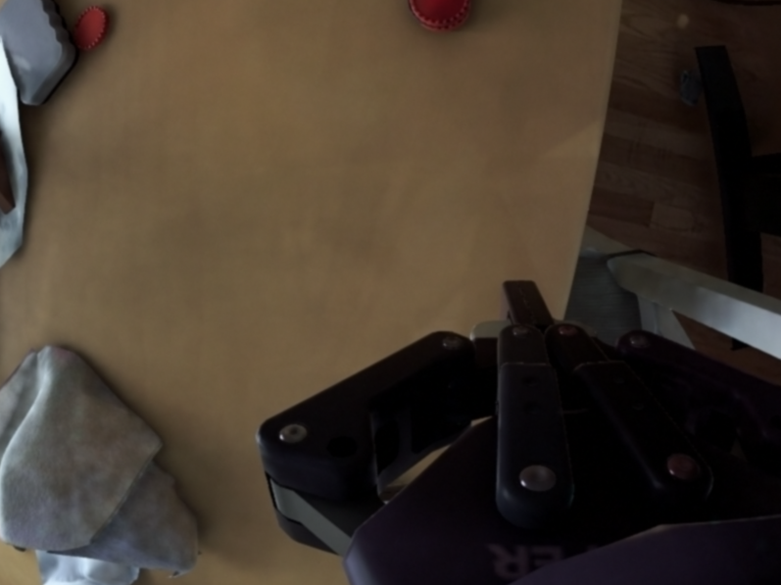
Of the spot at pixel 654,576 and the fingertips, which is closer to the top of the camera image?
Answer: The fingertips are closer to the top edge than the spot at pixel 654,576.
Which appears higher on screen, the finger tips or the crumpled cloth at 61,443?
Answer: The finger tips are higher in the 2D image.
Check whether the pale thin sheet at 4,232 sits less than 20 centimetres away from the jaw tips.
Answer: no
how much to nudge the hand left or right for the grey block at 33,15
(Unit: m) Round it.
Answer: Roughly 0.33 metres left.
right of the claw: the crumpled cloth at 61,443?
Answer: no
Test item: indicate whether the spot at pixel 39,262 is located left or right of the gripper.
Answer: Left!
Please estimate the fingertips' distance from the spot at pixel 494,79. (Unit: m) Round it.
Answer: approx 0.15 metres
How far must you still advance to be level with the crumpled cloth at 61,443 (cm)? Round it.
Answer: Roughly 4 centimetres.
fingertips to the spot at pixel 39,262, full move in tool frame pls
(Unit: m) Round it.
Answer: Move 0.34 metres left, 0.03 metres down and 0.13 metres forward.
